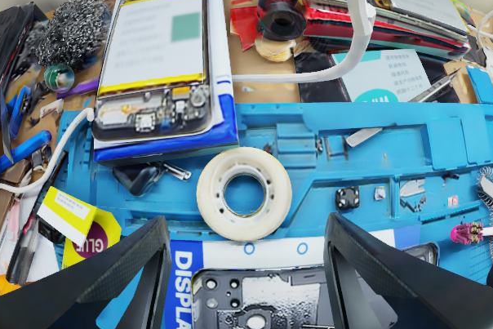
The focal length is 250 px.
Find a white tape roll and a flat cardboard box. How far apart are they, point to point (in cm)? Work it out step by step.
White tape roll: at (265, 167), depth ≈ 13.6 cm
Flat cardboard box: at (221, 81), depth ≈ 14.4 cm
Offset in the image plane ≈ 5.6 cm
Depth offset = 14.4 - 13.6 = 0.8 cm
Total distance = √(offset in the image plane² + depth offset²) = √(5.6² + 0.8²) = 5.7 cm
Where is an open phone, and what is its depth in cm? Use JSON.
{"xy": [154, 15], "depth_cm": 15.3}
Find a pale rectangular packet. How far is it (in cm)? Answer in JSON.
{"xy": [401, 70], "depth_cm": 16.3}
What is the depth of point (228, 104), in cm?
13.8
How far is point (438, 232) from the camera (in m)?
0.131
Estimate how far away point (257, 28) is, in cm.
18.2
